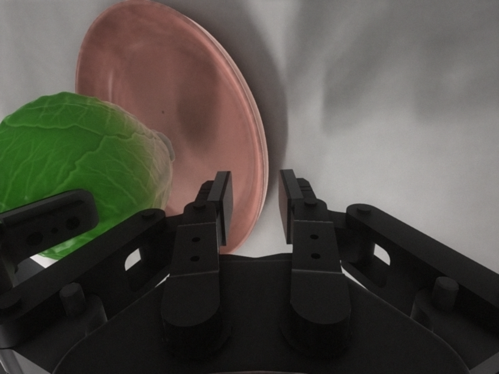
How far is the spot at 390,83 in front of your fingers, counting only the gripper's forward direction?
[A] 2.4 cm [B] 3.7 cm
A
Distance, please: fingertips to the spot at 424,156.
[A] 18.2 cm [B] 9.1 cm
B
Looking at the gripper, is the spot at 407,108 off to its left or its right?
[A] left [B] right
B
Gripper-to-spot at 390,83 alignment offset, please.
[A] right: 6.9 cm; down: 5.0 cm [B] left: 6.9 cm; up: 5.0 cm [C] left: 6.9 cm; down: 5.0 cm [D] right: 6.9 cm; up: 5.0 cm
D
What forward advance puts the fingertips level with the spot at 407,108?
1.9 cm
